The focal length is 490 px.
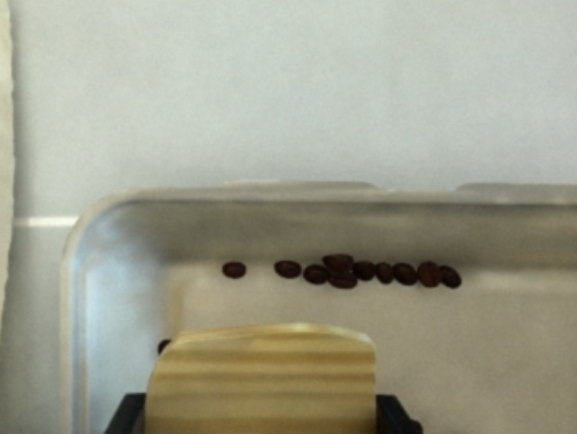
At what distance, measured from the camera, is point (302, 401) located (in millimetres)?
145

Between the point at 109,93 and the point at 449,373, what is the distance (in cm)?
18.3

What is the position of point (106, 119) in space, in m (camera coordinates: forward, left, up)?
(0.194, 0.077, 0.041)

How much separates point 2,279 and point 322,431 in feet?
0.431

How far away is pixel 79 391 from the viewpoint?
6.43 inches

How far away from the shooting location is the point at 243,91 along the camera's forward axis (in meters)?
0.198

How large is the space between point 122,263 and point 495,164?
155mm

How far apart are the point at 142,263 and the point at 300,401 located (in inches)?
3.24

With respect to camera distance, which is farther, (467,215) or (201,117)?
(201,117)

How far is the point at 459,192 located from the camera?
16.5cm

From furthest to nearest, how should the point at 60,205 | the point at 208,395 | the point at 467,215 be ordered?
the point at 60,205 > the point at 467,215 > the point at 208,395

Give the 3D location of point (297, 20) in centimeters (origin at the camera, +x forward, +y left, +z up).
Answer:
(19.7, -0.3, 8.1)

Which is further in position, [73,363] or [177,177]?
[177,177]

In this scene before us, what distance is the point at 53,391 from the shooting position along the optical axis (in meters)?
0.202

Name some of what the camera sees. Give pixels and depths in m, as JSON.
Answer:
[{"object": "wooden block", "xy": [287, 396], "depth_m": 0.145}]

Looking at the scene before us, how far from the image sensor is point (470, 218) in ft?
0.574

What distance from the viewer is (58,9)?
0.188 meters

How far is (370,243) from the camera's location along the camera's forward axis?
7.49 inches
